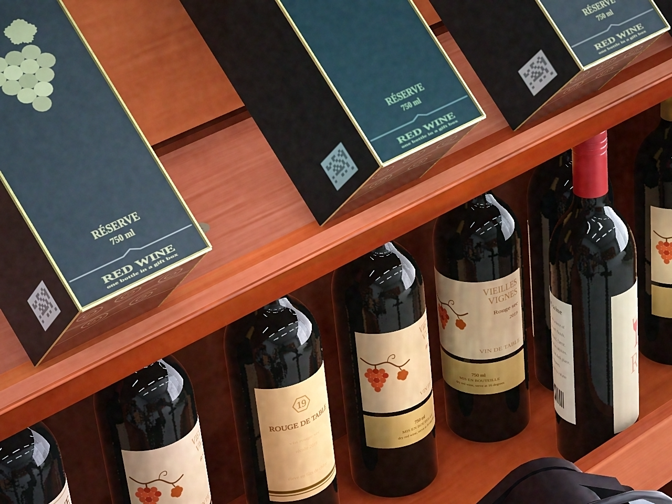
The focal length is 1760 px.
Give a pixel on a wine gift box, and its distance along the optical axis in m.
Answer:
[317, 77], 1.124 m

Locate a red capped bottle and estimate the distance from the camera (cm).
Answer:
[609,405], 143.6 cm

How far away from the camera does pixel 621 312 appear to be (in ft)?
4.591

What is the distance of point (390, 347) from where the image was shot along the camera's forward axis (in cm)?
138.9

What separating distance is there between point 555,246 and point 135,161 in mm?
463

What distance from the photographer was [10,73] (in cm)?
102.4

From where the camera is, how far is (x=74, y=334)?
1038 mm

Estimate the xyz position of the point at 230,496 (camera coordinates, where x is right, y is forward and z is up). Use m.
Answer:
(-0.089, 1.479, -0.206)

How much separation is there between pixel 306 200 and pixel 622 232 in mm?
311

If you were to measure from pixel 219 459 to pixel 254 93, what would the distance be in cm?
38.9

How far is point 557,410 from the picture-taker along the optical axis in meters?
1.468

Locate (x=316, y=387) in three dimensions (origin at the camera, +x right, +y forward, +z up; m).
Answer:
(-0.015, 1.345, -0.104)

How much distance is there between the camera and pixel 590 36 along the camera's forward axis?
122.5cm

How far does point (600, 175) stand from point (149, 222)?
0.462 meters

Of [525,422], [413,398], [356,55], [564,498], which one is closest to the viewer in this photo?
[564,498]

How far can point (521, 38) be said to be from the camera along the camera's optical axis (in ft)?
4.085

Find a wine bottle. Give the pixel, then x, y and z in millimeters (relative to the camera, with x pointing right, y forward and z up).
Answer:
[495,359], at (134, 1475, -90)

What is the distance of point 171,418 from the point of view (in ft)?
4.159

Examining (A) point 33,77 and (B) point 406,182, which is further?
(B) point 406,182

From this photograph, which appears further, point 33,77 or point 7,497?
point 7,497
